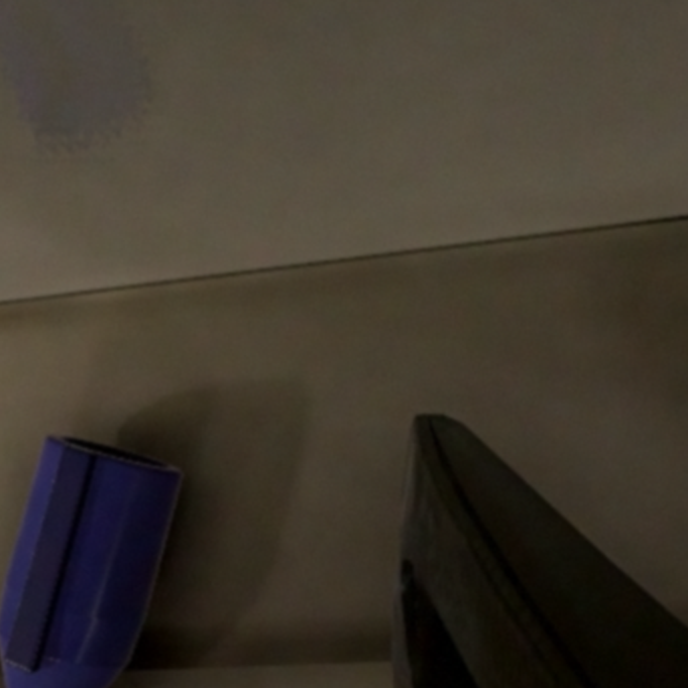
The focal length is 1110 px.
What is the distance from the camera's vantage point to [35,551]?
0.450 ft

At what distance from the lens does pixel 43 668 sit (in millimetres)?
138

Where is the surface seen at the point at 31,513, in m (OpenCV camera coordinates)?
(-0.040, 0.022, 0.141)

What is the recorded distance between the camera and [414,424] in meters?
0.10

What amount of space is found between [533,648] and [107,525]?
0.08 m

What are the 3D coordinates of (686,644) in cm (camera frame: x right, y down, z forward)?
(1.9, 1.7, 6.7)

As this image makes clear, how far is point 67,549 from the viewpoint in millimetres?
137

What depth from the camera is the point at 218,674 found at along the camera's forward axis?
0.15m

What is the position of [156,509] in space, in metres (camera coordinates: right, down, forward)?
(-0.024, 0.021, 0.143)

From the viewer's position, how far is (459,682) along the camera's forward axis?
92 mm

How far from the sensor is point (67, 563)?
0.451ft

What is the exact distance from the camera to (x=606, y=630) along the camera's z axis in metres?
0.07

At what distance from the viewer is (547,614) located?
69 mm

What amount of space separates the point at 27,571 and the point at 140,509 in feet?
0.05
